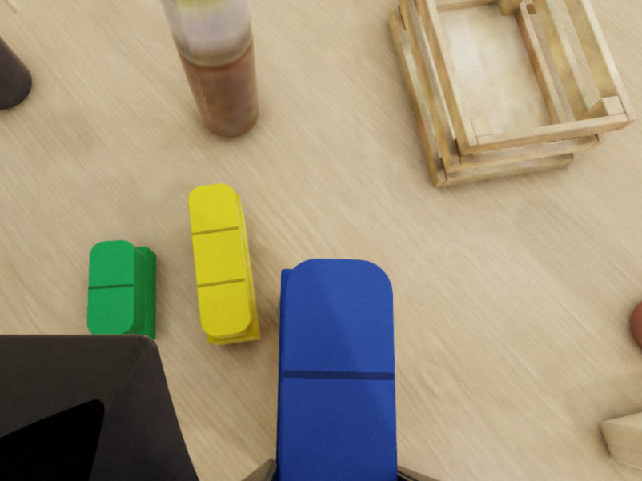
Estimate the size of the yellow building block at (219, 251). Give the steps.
True size ≈ 9.8 cm
Edges: (211, 184), (232, 343)
Size in pixels = sqrt((232 - 211)^2 + (343 - 184)^2) = 160 px
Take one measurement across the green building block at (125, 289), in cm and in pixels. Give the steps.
True size ≈ 4.7 cm
Edges: (88, 289), (155, 289)
Size in pixels = 155 - 88 = 67 px
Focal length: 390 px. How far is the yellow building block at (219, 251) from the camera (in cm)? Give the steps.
Depth = focal length * true size / size in pixels = 390 * 9.8 / 160 = 23.9 cm
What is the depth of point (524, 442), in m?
0.26
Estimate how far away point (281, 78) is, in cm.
31.7
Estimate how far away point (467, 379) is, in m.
0.27
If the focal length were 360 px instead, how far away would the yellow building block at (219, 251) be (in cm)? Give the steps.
Depth = focal length * true size / size in pixels = 360 * 9.8 / 160 = 22.1 cm
